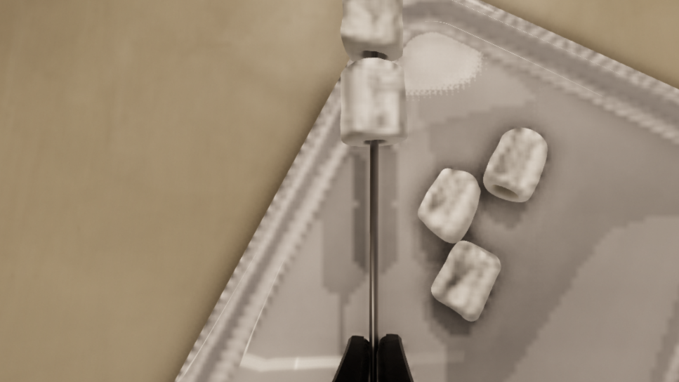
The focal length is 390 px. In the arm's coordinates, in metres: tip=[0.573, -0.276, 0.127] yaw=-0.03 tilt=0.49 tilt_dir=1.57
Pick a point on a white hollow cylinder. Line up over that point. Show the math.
White hollow cylinder: at (374, 82)
Going straight down, the gripper lands at: (380, 322)
Gap right in the picture: about 0.001 m
Gap up in the picture: about 0.080 m
Picture right, in the arm's axes = (cos(yaw), sin(yaw)) = (cos(-0.03), sin(-0.03)) = (1.000, -0.030)
Picture up, in the arm's axes = (-sin(yaw), cos(yaw)) = (0.030, 1.000)
Move = gap right * picture right + gap up * picture up = 0.001 * (1.000, -0.030) + 0.080 * (0.030, 1.000) = (0.003, 0.080) m
New position = tip + move = (0.573, -0.276) + (0.003, 0.080) = (0.576, -0.196) m
Distance to move = sqrt(0.003^2 + 0.080^2) = 0.080 m
Lined up already (within 0.02 m)? 0.080 >= 0.02, so no
